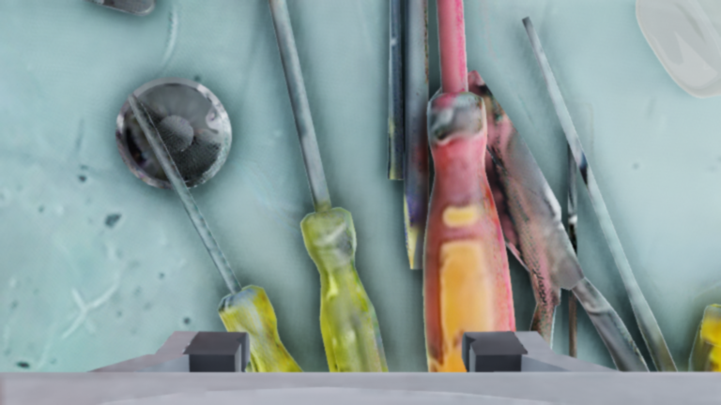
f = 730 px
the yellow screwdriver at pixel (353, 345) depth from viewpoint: 23.8 centimetres
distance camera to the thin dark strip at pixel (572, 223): 26.1 centimetres
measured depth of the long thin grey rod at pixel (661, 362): 26.2 centimetres
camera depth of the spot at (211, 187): 25.1 centimetres
